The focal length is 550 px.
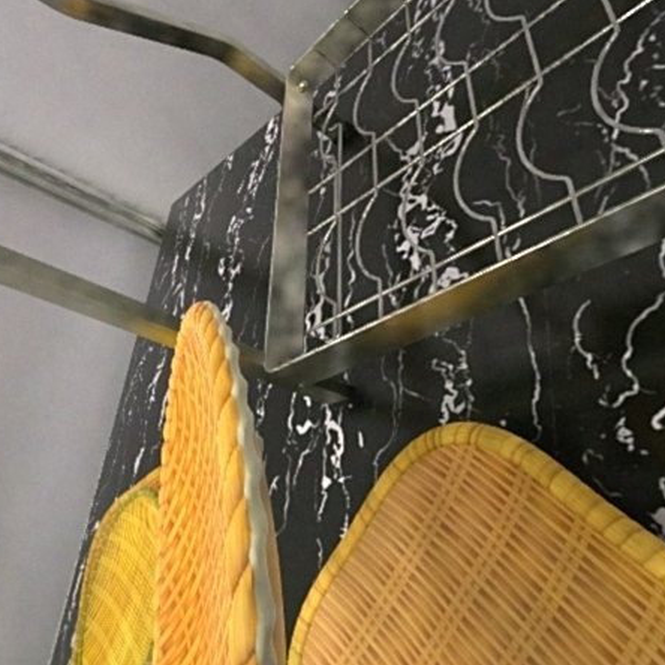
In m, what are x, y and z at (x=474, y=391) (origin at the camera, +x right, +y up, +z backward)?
(0.079, -0.032, -0.310)

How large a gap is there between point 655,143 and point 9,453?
765 mm

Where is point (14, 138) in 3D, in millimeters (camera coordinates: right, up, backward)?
(-451, 275, -752)

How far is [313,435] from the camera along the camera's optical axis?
40.1 cm

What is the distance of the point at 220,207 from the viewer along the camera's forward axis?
68.4cm

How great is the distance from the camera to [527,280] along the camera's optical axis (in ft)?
0.763

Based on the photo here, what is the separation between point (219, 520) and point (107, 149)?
0.715 meters

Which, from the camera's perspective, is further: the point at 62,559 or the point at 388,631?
the point at 62,559

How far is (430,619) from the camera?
27.4cm

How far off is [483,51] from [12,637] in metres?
0.807

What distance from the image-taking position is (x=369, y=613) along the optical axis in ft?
0.970

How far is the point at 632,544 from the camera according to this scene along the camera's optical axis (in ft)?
0.672

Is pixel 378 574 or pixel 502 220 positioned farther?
pixel 502 220

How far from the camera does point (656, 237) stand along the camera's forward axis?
0.674 ft

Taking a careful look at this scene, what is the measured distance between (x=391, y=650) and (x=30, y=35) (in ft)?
2.247

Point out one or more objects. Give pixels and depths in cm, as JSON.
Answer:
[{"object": "small orange woven plate", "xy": [208, 538], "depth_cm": 19.6}, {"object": "metal dish rack", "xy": [629, 220], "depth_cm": 19.7}]

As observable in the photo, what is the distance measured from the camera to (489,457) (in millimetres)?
264

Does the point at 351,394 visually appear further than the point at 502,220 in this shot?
Yes
